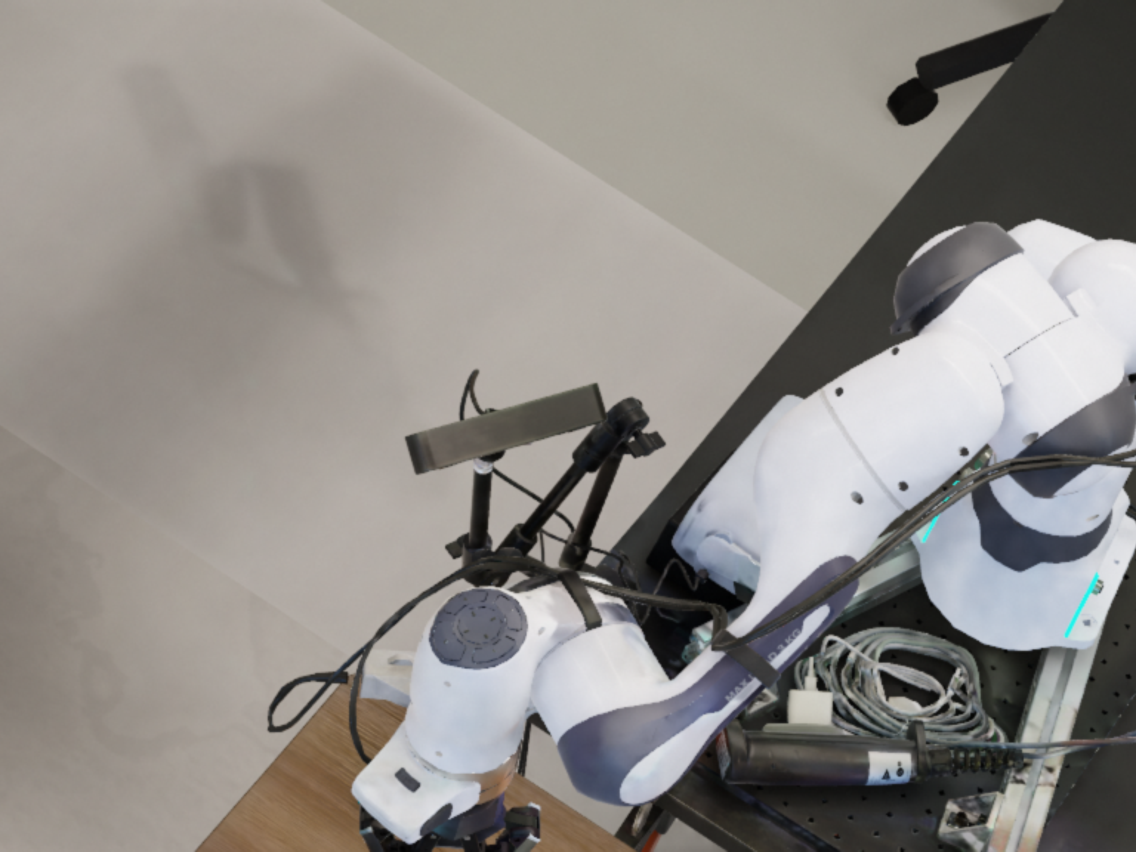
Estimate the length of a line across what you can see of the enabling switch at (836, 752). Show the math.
True size ≈ 26.0 cm
Opposite edges: (717, 751), (1023, 754)
Size in the image = √((1023 - 717)² + (754 - 751)²) = 306 px
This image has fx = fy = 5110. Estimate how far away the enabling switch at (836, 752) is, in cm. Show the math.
Distance from the camera = focal length × true size / size in the image = 5110 × 26.0 / 306 = 434.2 cm
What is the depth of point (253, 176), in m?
5.524
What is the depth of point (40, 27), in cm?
557.6
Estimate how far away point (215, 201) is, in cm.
548.5
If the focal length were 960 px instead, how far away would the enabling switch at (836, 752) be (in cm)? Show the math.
Distance from the camera = focal length × true size / size in the image = 960 × 26.0 / 306 = 81.6 cm
